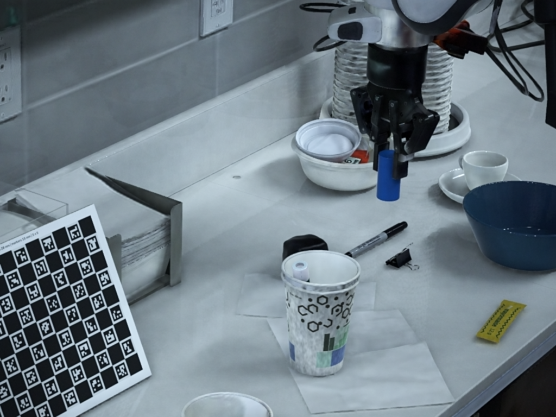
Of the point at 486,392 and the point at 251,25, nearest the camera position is the point at 486,392.
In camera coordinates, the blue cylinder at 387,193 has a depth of 235 cm.
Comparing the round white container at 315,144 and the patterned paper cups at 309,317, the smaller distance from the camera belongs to the patterned paper cups.
